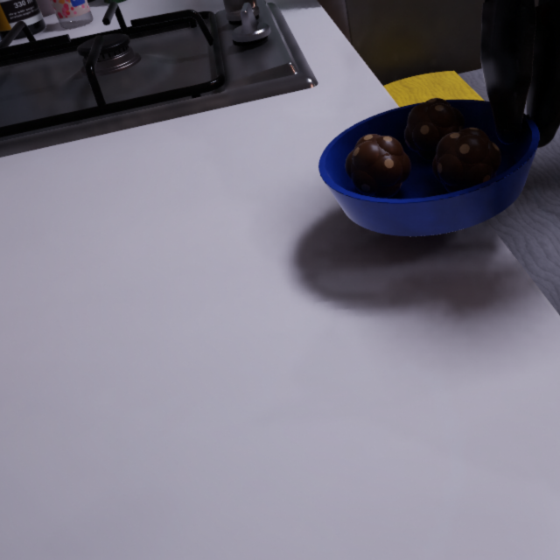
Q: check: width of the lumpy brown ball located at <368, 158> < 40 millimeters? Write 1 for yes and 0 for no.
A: 1
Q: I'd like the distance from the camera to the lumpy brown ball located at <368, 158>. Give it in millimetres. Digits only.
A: 288
